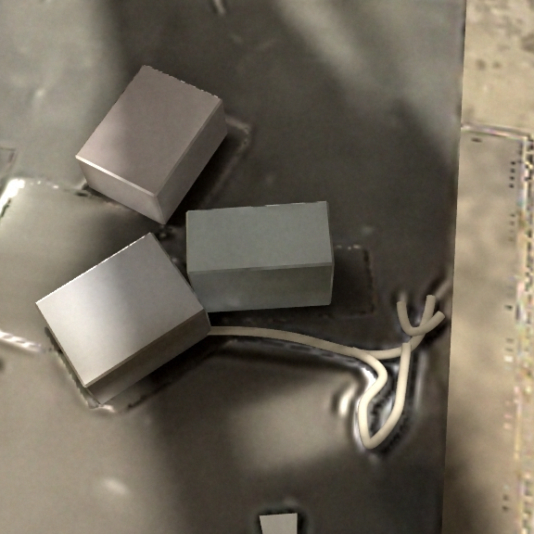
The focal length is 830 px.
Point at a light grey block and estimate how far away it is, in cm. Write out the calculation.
Location: (104, 331)
Opposite edges: (64, 356), (186, 280)
Apparent span = √((186 − 64)² + (356 − 280)²) = 144 px
True span ≈ 3.5 cm
Depth = focal length × true span / apparent span = 830 × 3.5 / 144 = 20.2 cm
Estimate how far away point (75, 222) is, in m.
0.239
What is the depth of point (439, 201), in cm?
23.1
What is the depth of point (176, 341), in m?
0.211
